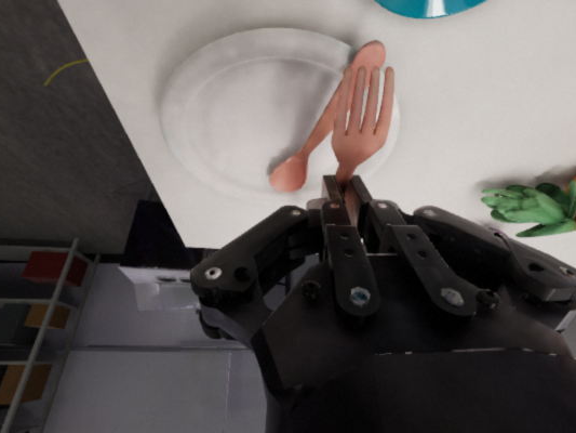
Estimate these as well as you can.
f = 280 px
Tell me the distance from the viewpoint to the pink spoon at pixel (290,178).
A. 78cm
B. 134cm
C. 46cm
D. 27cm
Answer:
D
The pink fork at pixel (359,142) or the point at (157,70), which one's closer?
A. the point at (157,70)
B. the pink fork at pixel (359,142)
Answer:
B
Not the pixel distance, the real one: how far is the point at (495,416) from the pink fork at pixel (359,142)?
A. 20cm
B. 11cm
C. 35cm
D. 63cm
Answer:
B
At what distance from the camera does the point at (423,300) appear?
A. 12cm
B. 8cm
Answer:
B
